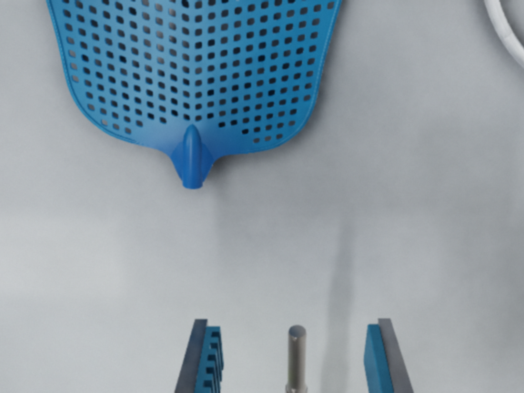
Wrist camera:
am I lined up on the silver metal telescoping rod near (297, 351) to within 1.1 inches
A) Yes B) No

A

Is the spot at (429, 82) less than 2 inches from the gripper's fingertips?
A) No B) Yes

A

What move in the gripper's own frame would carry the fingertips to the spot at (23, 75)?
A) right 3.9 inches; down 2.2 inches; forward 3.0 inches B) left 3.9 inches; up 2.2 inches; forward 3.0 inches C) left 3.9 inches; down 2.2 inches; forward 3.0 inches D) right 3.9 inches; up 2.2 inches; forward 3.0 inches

B

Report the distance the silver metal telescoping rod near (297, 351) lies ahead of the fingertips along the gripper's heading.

0.3 inches

